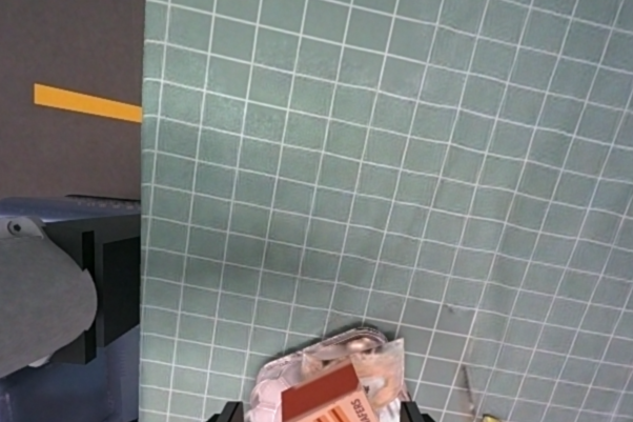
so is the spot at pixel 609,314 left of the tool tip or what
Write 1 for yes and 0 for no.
0
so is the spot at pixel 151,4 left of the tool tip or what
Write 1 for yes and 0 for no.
1
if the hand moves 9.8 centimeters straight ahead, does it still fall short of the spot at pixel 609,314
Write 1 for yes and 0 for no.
1
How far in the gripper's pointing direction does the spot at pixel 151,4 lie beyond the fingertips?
~17.6 centimeters
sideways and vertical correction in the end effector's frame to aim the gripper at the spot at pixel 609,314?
36.7 centimeters right, 2.9 centimeters down
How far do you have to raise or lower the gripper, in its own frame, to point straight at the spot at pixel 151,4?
31.8 centimeters up
